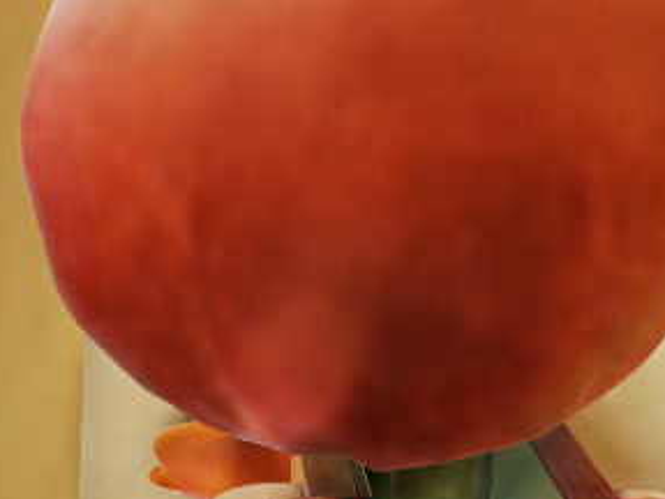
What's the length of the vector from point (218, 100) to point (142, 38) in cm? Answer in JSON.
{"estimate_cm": 1.1}
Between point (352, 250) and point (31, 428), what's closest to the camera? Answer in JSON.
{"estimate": "point (352, 250)"}
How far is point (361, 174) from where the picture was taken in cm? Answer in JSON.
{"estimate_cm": 10.7}
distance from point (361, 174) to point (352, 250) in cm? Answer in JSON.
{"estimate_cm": 0.7}
